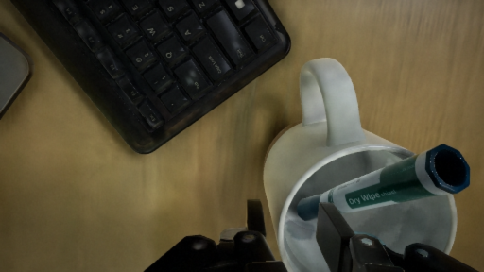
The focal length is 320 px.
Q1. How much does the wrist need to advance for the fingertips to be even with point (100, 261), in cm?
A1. 9.7 centimetres

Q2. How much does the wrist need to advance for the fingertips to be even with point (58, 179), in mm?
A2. 95 millimetres

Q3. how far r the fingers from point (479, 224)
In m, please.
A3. 0.221 metres

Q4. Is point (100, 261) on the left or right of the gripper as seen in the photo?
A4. Left

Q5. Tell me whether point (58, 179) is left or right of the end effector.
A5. Left

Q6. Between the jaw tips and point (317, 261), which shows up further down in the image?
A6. Point (317, 261)

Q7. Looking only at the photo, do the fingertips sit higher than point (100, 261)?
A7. Yes

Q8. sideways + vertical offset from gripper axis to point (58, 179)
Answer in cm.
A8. 17.4 centimetres to the left, then 1.2 centimetres down

